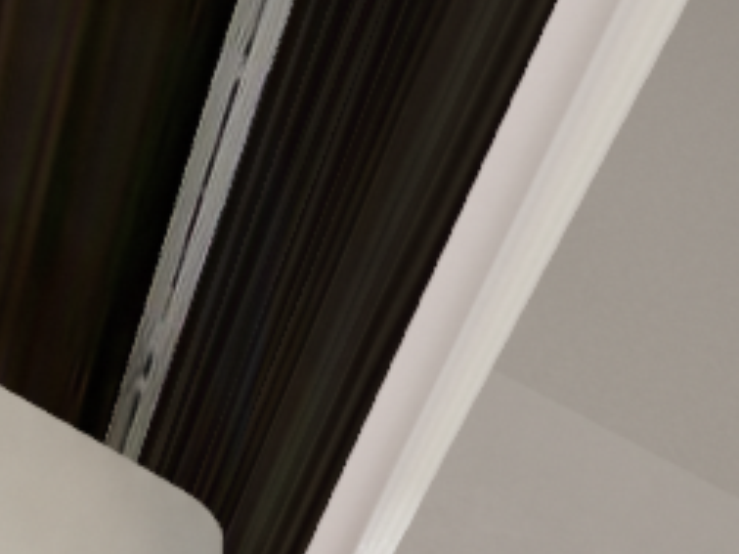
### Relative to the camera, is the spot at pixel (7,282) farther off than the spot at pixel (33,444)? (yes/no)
yes

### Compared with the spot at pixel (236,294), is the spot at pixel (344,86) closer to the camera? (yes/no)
yes

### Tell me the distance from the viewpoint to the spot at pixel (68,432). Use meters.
approximately 1.35 meters

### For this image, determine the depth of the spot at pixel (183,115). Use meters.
approximately 1.51 meters

